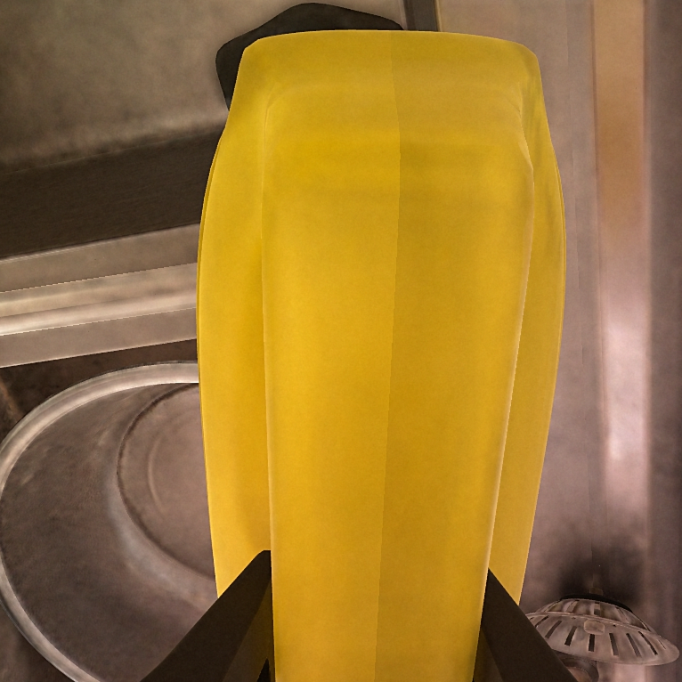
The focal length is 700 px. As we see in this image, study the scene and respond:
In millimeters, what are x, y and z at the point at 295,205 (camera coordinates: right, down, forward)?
(-4, -11, 56)

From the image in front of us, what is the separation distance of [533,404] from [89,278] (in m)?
0.256

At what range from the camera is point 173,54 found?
18.74 inches

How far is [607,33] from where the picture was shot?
257 millimetres

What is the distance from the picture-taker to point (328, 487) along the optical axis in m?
0.067

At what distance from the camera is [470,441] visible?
0.064 metres

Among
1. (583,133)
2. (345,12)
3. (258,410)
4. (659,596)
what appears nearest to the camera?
(258,410)

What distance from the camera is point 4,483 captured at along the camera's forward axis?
20.50 inches

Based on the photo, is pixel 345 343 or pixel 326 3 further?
pixel 326 3

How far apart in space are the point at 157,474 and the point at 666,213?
49.9 centimetres

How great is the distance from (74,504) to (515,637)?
0.605 m

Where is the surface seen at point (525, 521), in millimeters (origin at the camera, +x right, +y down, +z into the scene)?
(33, 33, 127)

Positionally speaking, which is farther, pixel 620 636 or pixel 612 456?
pixel 620 636

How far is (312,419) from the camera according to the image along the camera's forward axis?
0.208 feet

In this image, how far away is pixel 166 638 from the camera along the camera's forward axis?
25.90 inches

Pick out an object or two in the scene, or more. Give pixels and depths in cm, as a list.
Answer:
- yellow dish soap bottle [448,300]: 5.8 cm

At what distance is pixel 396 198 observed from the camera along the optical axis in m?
0.056

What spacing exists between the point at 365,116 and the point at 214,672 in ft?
0.184
